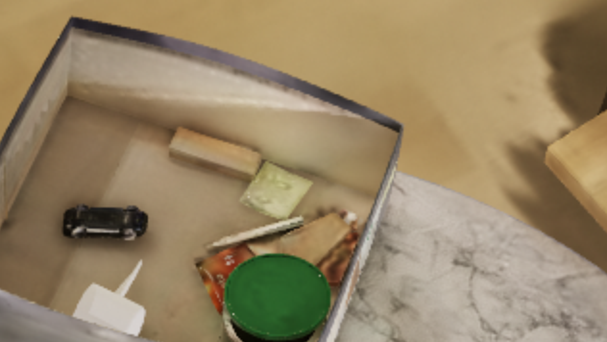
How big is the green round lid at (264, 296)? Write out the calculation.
Real span ≈ 8.8 cm
Endpoints: (223, 296), (330, 296)
Apparent span = 330 - 223 = 107 px
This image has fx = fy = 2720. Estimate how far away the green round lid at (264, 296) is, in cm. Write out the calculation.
Distance from the camera = focal length · real span / apparent span = 2720 · 8.8 / 107 = 223.7 cm
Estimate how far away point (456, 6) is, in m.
3.41
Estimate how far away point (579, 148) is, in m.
2.38
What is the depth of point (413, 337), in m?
2.32
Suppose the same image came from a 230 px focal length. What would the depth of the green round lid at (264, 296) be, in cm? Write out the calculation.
Distance from the camera = focal length · real span / apparent span = 230 · 8.8 / 107 = 18.9 cm
